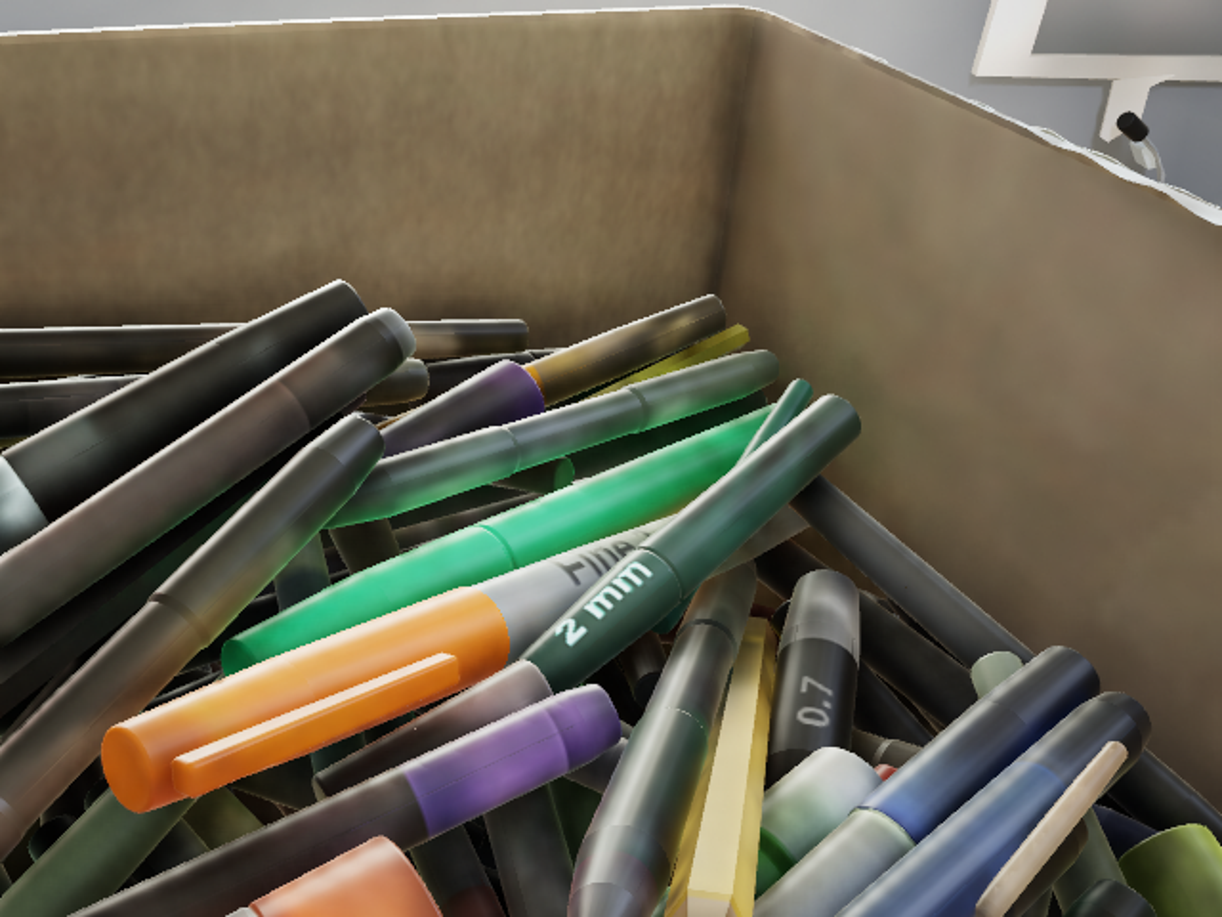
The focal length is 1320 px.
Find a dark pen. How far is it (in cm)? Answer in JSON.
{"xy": [218, 453], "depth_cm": 17.1}
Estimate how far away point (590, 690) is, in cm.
15.8
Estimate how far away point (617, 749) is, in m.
0.17
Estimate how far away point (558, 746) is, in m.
0.15
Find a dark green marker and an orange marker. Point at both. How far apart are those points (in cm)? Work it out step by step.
Dark green marker: pixel (657, 591), depth ≈ 17.9 cm
Orange marker: pixel (375, 661), depth ≈ 15.4 cm
Gap across the image ≈ 3.4 cm
Depth gap = 17.9 - 15.4 = 2.5 cm
Total distance = √(gap across the image² + depth gap²) = √(3.4² + 2.5²) = 4.2 cm
